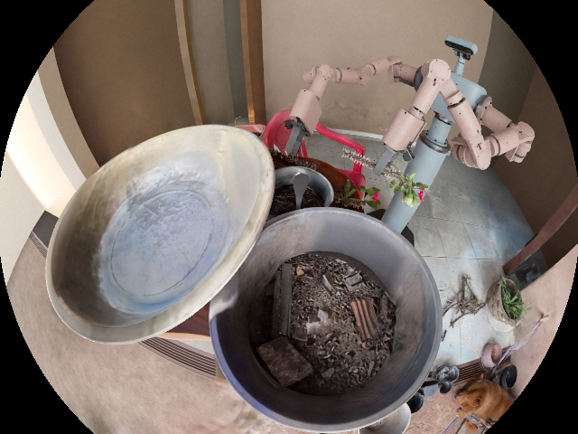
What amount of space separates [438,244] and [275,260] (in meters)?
1.642

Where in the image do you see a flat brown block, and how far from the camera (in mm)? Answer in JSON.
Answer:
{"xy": [286, 358], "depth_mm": 217}

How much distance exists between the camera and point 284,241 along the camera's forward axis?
1.042 feet

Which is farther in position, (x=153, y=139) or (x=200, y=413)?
(x=200, y=413)

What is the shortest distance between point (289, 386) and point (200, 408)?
1.057 metres

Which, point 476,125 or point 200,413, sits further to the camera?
point 200,413

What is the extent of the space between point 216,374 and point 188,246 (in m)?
0.913

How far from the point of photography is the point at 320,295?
29.4cm

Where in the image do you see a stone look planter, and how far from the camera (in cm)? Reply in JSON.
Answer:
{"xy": [500, 292], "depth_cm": 80.1}

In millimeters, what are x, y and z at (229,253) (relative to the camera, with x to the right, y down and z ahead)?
(-72, 45, 236)

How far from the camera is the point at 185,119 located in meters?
1.710

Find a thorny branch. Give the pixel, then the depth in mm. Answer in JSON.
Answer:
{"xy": [407, 197], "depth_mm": 444}

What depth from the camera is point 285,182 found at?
42.5 centimetres

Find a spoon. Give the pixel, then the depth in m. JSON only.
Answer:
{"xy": [300, 187], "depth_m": 0.245}

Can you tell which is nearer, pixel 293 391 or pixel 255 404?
pixel 255 404

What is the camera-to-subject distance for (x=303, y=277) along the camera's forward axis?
0.318 metres

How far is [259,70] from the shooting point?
5.680 ft

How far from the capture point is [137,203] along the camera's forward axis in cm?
50.1

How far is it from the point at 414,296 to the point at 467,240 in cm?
187.0

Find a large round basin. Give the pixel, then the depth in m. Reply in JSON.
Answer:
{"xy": [117, 250], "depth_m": 0.393}

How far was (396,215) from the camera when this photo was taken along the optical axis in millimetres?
1145

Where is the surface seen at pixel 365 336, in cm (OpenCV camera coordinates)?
(11.2, 17.5, 24.3)
